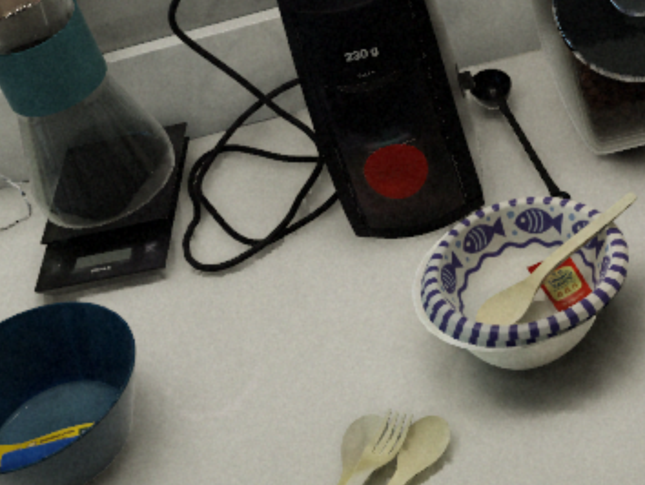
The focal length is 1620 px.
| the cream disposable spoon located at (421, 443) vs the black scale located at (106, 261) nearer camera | The cream disposable spoon |
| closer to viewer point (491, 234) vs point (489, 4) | Point (491, 234) |
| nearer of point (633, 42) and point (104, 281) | Point (633, 42) |
